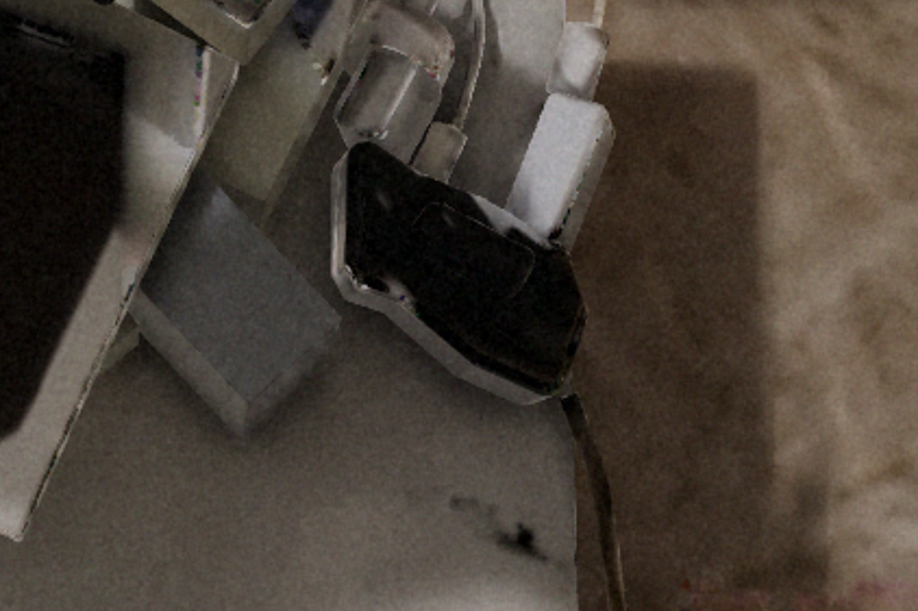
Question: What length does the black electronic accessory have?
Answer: The actual length of the black electronic accessory is close to 88 millimeters.

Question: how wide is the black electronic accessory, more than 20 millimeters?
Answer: Yes

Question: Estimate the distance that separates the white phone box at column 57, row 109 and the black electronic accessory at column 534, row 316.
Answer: The white phone box at column 57, row 109 and the black electronic accessory at column 534, row 316 are 161 millimeters apart.

